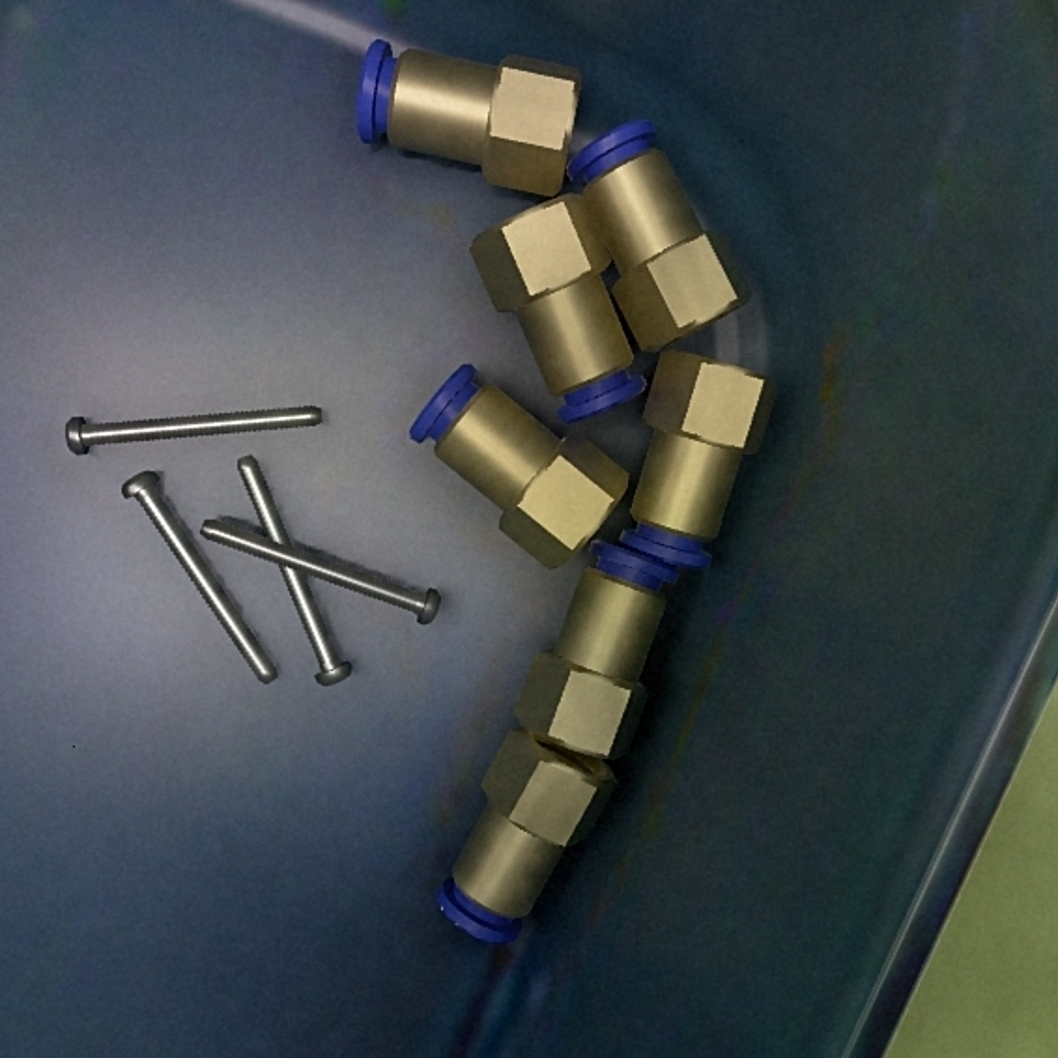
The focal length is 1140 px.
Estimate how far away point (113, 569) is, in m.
0.155
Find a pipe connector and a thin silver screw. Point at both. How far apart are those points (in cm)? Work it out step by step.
Pipe connector: at (453, 94), depth ~ 14.0 cm
Thin silver screw: at (214, 529), depth ~ 14.8 cm
Gap across the image ~ 6.2 cm
Depth gap = 14.8 - 14.0 = 0.8 cm
Total distance = sqrt(gap across the image**2 + depth gap**2) = sqrt(6.2**2 + 0.8**2) = 6.3 cm
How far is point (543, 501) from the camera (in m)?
0.144
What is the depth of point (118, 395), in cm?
15.3
